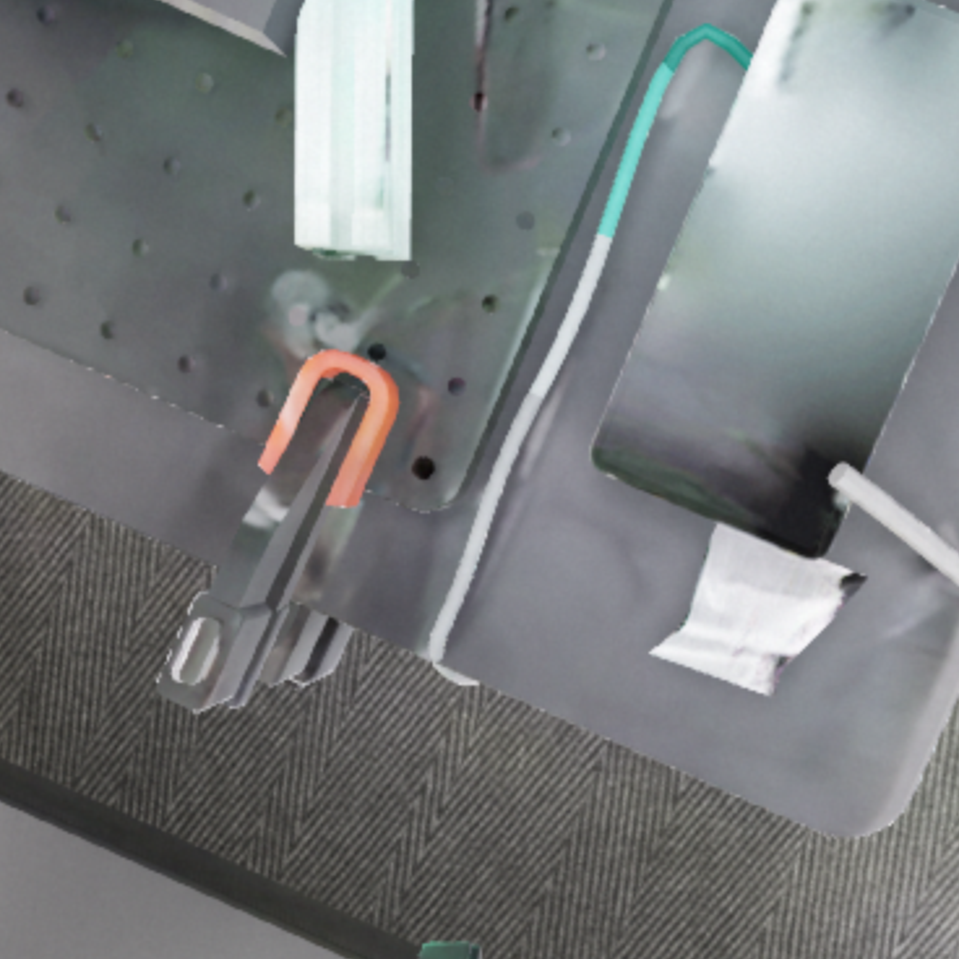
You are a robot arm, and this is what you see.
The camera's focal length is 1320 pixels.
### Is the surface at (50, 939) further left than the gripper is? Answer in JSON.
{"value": true}

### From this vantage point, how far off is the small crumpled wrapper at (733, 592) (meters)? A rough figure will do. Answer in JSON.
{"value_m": 0.38}

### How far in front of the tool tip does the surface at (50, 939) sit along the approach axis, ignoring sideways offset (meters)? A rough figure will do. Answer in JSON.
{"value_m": 0.26}

